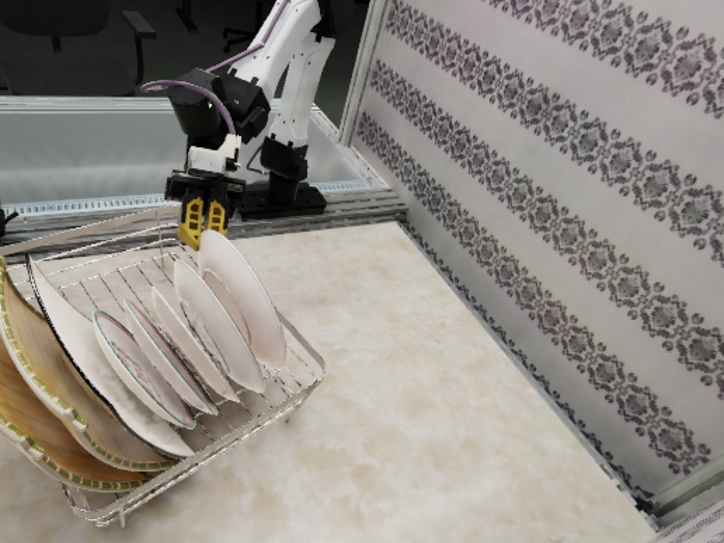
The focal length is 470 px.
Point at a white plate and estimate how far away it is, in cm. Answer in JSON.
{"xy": [152, 348], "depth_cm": 49.7}
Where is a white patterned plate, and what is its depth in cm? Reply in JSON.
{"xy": [197, 303], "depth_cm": 53.6}
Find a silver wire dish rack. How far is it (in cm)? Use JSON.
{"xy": [126, 500], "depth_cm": 44.2}
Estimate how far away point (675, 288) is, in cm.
63.5
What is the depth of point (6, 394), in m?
0.426
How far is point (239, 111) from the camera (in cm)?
67.8
